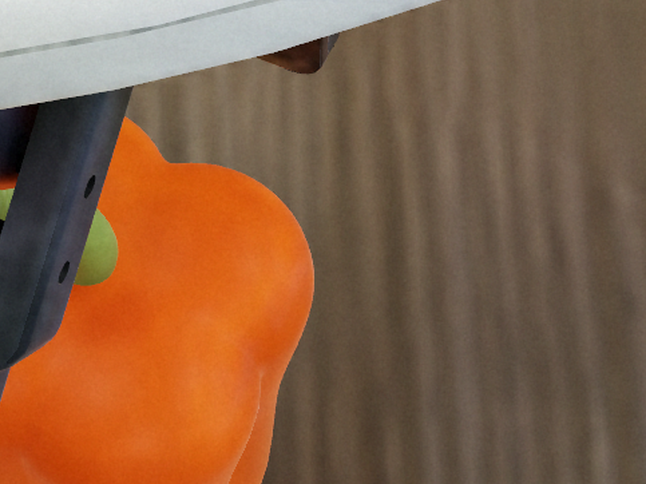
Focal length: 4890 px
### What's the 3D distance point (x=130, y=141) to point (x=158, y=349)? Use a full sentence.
As the crow flies, point (x=130, y=141) to point (x=158, y=349) is 1.1 inches.

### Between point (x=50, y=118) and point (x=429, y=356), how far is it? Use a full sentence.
distance from point (x=429, y=356) to point (x=50, y=118) is roughly 5.5 inches

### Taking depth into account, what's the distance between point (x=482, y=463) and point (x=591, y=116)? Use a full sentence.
A straight line from point (x=482, y=463) to point (x=591, y=116) would be 2.1 inches long.

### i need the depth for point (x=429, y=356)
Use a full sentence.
From where the picture was taken, point (x=429, y=356) is about 23.3 inches away.

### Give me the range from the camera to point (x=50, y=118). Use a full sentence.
In this image, the depth of point (x=50, y=118) is roughly 18.2 inches.

